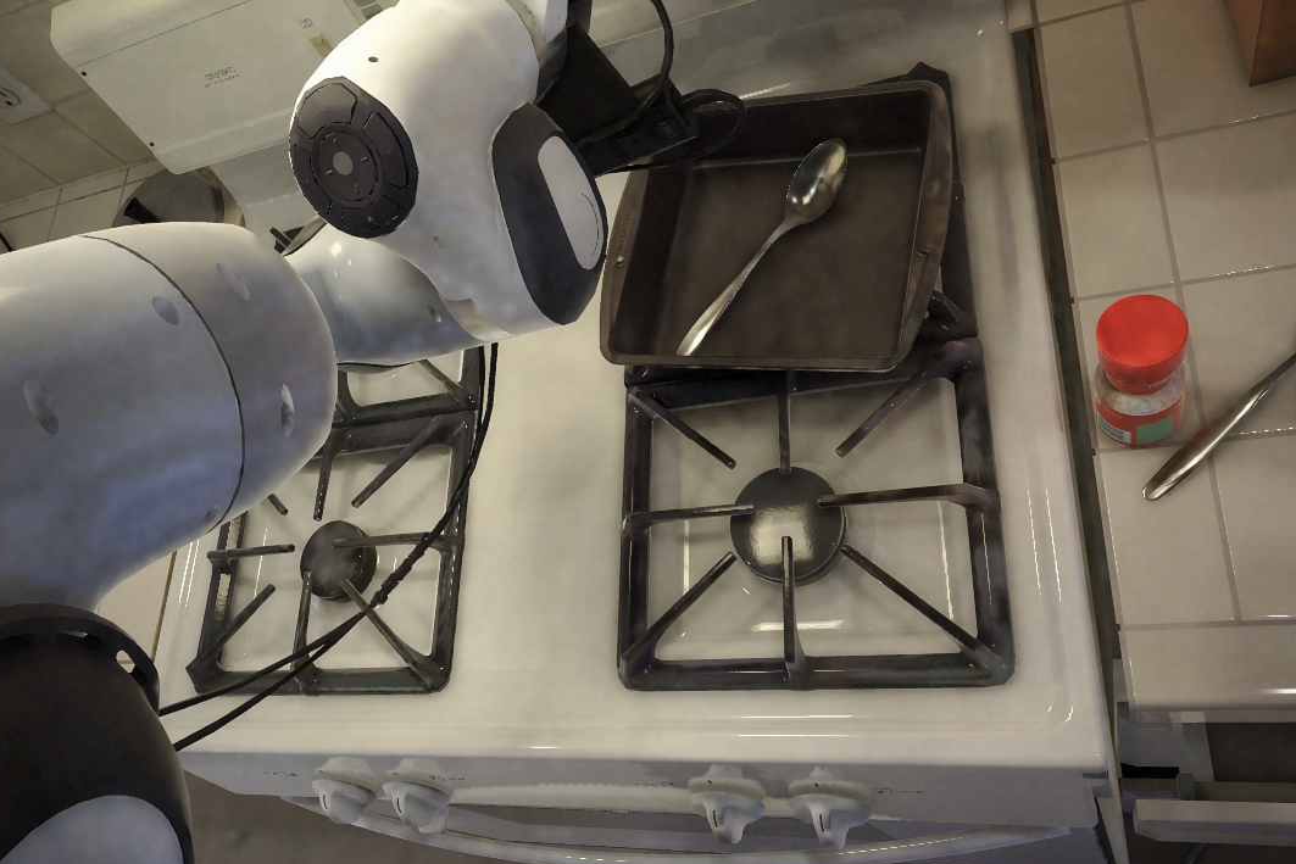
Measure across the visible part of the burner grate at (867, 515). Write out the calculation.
Real size ≈ 25.3 cm
Opposite edges: (620, 525), (1002, 511)
Size in pixels = √((1002 − 620)² + (525 − 511)²) = 382 px
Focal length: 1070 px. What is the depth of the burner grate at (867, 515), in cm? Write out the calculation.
Distance = focal length × real size / size in pixels = 1070 × 25.3 / 382 = 70.9 cm
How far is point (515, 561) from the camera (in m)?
0.825
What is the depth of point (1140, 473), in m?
0.646
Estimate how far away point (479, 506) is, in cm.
85.9
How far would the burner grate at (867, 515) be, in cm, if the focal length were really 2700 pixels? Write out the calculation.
Distance = focal length × real size / size in pixels = 2700 × 25.3 / 382 = 178.8 cm
